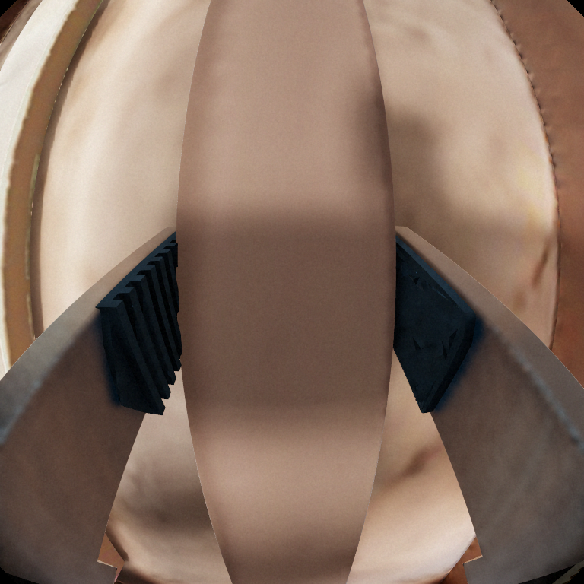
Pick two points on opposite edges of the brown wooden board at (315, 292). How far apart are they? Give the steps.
True size ≈ 4.7 cm
Edge pixels: (178, 292), (395, 292)
Size in the image = 395 - 178 = 217 px
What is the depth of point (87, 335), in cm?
2.9
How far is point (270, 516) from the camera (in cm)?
6.3
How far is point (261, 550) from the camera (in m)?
0.064
